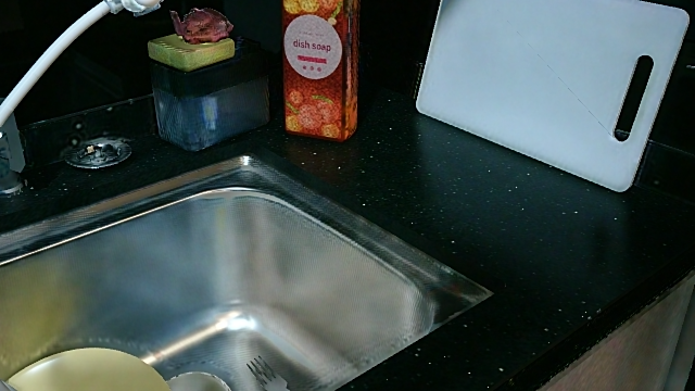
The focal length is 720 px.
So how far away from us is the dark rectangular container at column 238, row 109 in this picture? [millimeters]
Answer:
942
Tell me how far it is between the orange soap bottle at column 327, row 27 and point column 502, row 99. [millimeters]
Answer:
246
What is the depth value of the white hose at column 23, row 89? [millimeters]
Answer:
657
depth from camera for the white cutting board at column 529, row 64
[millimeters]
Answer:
905
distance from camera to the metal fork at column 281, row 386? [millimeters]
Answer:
869
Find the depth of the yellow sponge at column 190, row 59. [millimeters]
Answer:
840
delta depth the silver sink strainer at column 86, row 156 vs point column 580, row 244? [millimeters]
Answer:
152
